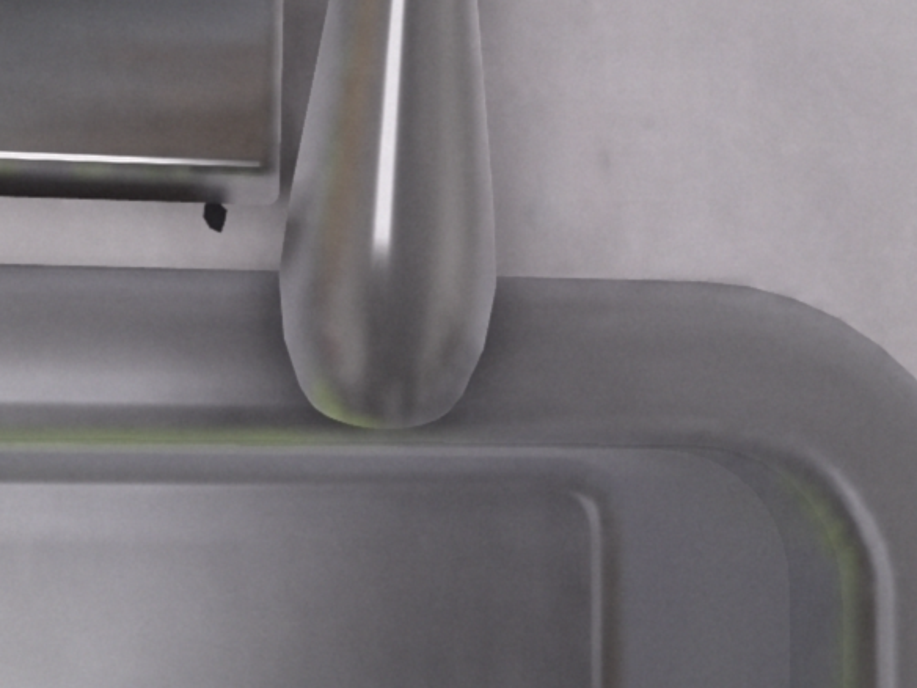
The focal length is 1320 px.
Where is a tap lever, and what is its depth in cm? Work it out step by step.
Pixel: (358, 256)
Edge pixels: (298, 154), (489, 154)
Size in pixels = 489 - 298 = 191 px
Physical size ≈ 1.4 cm
Distance = focal length · physical size / size in pixels = 1320 · 1.4 / 191 = 9.7 cm
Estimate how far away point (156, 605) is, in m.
0.18
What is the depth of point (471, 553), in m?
0.19
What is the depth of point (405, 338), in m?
0.10
